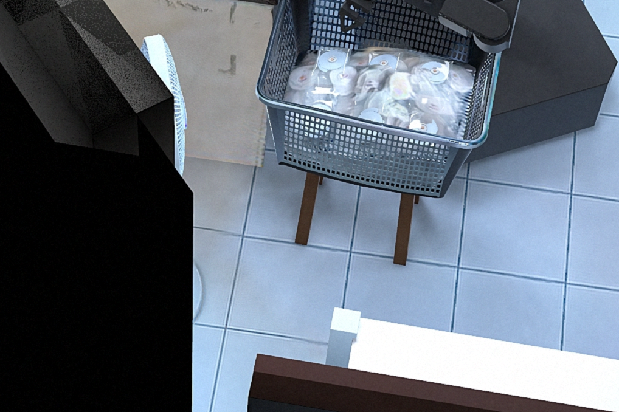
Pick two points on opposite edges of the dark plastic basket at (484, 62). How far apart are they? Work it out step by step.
Real span: about 57.4 cm
Edges: (263, 58), (490, 120)
Apparent span = sqrt((490 - 263)^2 + (120 - 58)^2) = 235 px
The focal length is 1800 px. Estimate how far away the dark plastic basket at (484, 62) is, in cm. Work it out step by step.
Distance = focal length * real span / apparent span = 1800 * 57.4 / 235 = 439.7 cm
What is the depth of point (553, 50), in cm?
515.6
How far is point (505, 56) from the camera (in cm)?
512.6
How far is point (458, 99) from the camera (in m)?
4.60
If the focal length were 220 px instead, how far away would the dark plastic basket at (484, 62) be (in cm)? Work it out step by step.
Distance = focal length * real span / apparent span = 220 * 57.4 / 235 = 53.7 cm
